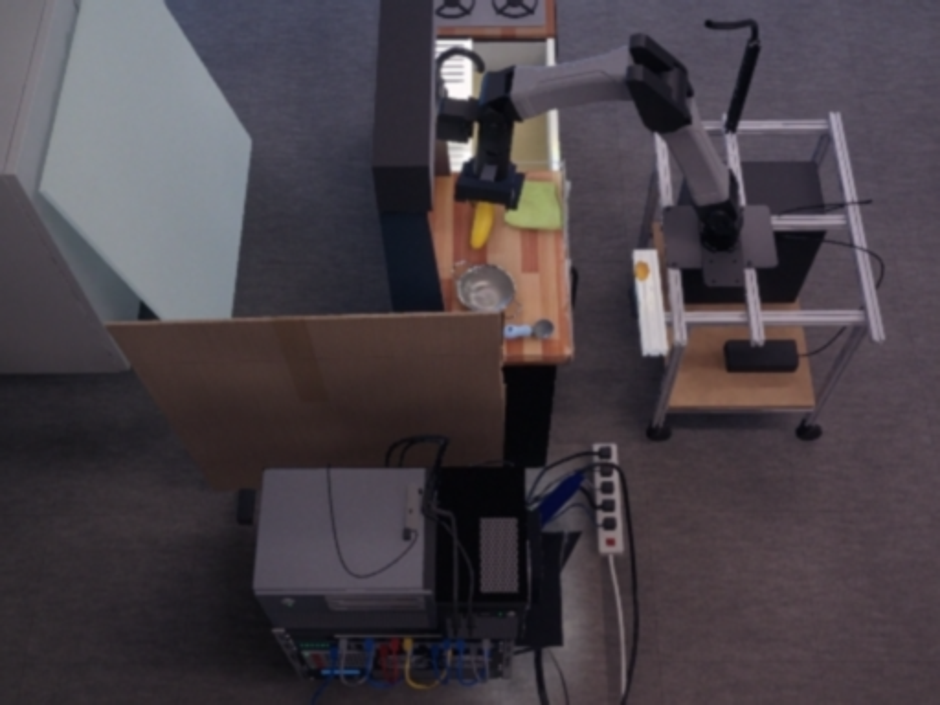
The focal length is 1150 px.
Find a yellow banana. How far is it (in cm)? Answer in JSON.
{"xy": [481, 212], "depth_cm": 199.0}
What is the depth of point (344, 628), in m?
1.853
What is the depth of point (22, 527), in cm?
230.9
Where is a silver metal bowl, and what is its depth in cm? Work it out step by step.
Position in the image: (476, 294)
Edges: (455, 281), (514, 294)
Size in pixels = √((514 − 455)² + (294 − 281)²) = 60 px
Actual size ≈ 10.0 cm
Distance = focal length × actual size ÷ size in pixels = 1150 × 10.0 ÷ 60 = 191.7 cm
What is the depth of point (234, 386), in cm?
185.1
